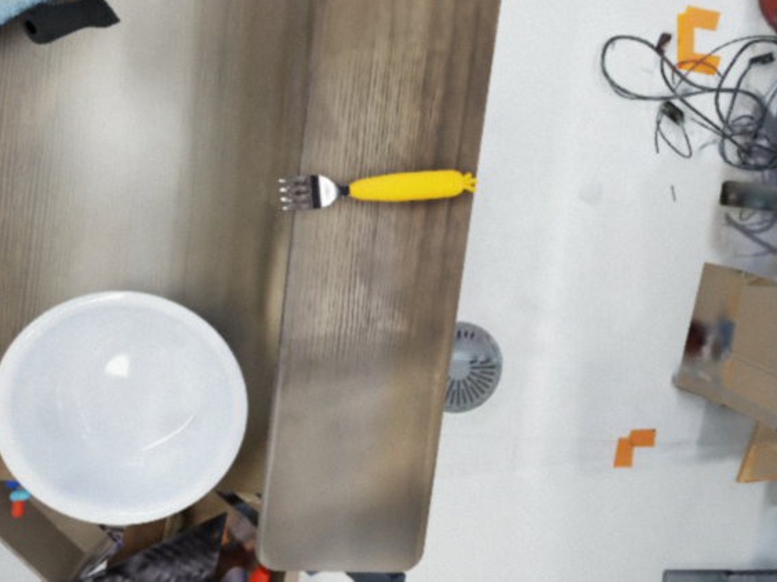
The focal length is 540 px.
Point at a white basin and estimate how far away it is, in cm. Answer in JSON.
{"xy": [112, 362], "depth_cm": 52.6}
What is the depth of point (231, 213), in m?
0.534
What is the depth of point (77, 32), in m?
0.498
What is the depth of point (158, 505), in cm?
48.4
